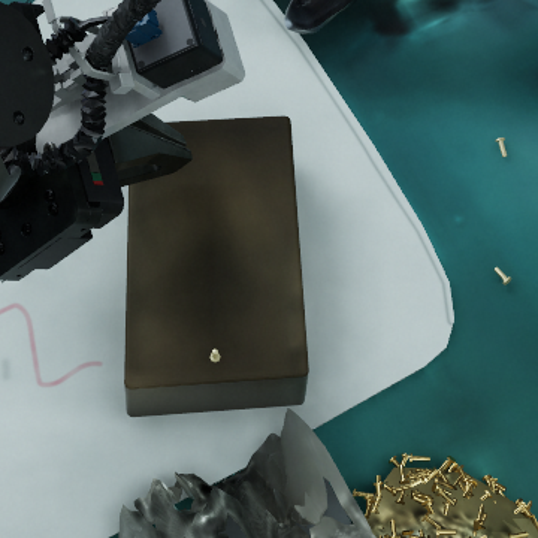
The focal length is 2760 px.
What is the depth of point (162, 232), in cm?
122.7
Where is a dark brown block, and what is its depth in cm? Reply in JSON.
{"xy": [239, 241], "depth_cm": 122.6}
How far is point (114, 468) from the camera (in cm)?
123.7
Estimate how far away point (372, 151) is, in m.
1.291
